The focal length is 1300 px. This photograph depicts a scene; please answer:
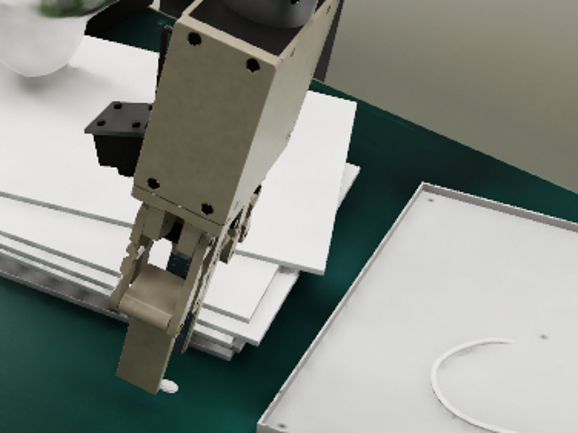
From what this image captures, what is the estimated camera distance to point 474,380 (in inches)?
25.21

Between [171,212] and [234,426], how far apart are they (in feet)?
0.454

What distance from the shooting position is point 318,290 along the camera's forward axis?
0.698m

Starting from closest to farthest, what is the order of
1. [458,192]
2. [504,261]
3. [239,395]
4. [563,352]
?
[239,395] → [563,352] → [504,261] → [458,192]

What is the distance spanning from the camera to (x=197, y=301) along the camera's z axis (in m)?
0.552

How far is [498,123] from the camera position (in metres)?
2.448

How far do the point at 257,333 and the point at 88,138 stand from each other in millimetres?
166

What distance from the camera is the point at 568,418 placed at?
2.036ft

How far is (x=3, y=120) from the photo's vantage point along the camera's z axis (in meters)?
0.717

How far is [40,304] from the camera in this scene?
0.644 m

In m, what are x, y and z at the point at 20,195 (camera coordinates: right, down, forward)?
(-0.136, -0.010, 0.665)

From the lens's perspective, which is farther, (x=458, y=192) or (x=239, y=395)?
(x=458, y=192)

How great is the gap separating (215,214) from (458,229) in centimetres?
28.6

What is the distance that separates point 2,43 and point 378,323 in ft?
0.838

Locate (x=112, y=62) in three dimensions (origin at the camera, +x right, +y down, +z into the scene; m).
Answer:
(-0.106, -0.093, 0.791)

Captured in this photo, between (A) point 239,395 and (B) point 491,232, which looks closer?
(A) point 239,395

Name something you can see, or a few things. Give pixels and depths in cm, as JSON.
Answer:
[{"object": "white board", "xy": [457, 356], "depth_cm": 65.5}, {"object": "white panel", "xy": [100, 247], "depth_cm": 64.9}]

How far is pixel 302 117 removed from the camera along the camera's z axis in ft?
2.569
